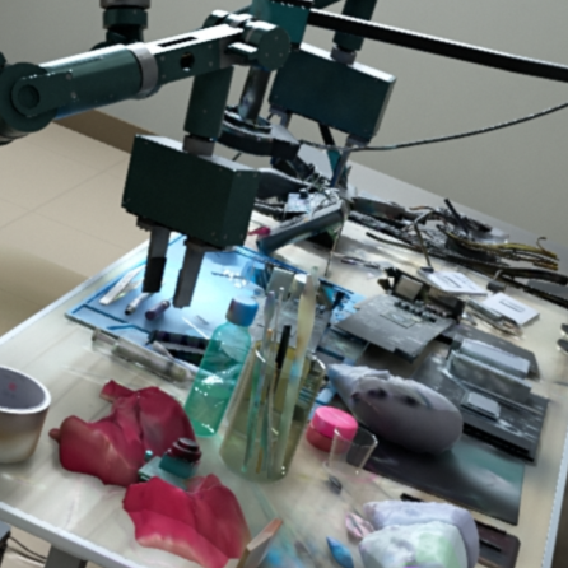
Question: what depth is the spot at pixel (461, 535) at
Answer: about 4.3 ft

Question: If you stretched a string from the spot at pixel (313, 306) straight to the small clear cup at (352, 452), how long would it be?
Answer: about 0.5 ft

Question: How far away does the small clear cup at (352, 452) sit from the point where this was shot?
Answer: about 4.7 ft

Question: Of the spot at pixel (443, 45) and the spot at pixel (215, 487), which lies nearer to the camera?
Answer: the spot at pixel (215, 487)

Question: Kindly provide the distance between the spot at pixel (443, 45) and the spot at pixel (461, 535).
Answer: about 2.0 ft

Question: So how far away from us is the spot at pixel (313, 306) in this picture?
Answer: about 4.5 ft

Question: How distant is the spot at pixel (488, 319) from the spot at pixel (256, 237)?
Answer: about 1.2 ft

